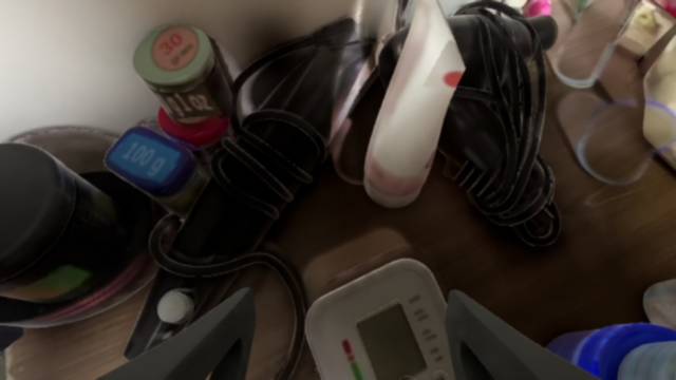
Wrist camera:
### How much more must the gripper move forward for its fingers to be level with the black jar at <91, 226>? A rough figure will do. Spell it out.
ten centimetres

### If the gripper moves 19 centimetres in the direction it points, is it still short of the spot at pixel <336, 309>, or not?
no

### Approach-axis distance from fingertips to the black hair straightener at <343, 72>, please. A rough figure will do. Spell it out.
twenty-five centimetres

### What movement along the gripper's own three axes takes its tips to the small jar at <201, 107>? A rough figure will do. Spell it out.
left: ten centimetres, up: three centimetres and forward: sixteen centimetres

